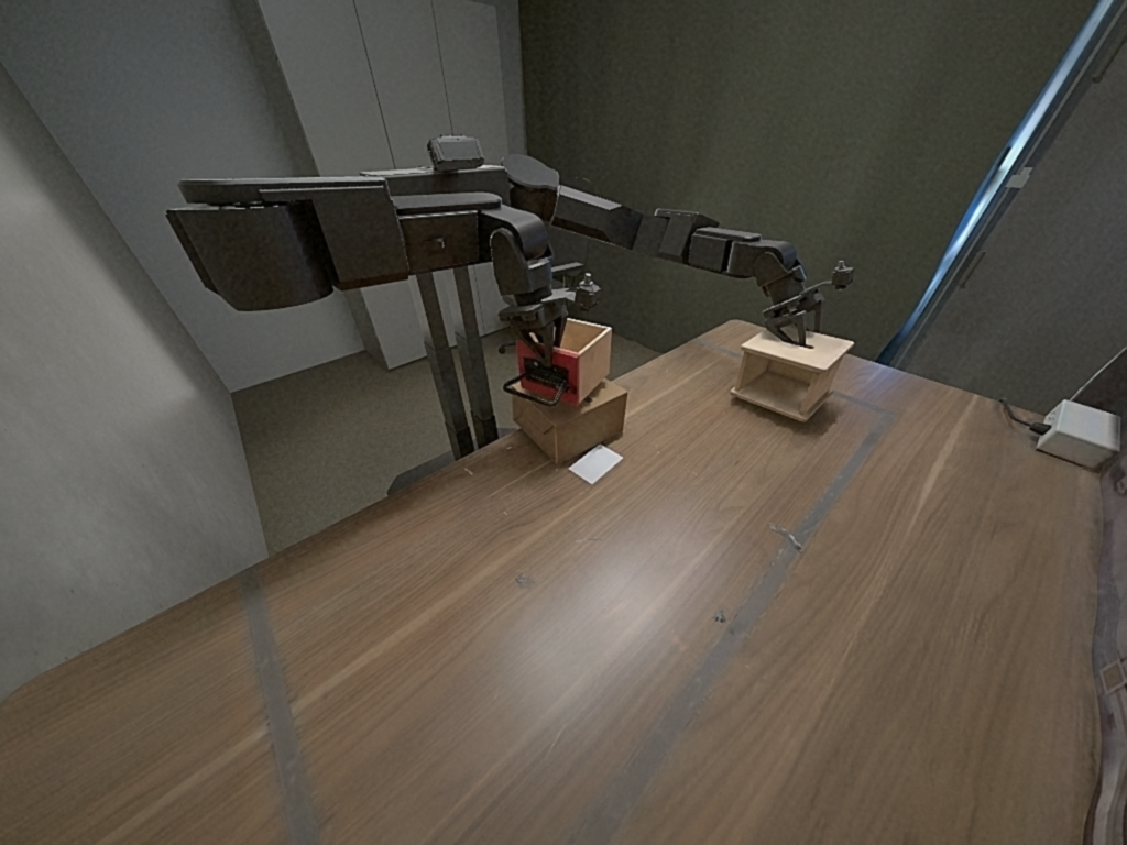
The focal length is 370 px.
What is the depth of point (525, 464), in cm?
64.3
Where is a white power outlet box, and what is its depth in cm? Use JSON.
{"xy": [1095, 436], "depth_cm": 60.7}
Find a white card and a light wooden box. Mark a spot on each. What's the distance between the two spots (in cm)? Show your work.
White card: at (588, 465), depth ≈ 63.6 cm
Light wooden box: at (772, 371), depth ≈ 81.8 cm
Gap in the image plane ≈ 46.4 cm
Depth gap = 81.8 - 63.6 = 18.2 cm
Straight-line distance = √(gap in the image plane² + depth gap²) = √(46.4² + 18.2²) = 49.8 cm
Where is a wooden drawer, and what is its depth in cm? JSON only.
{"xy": [571, 365], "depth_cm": 55.4}
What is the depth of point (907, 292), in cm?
164.3
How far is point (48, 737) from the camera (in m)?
0.36
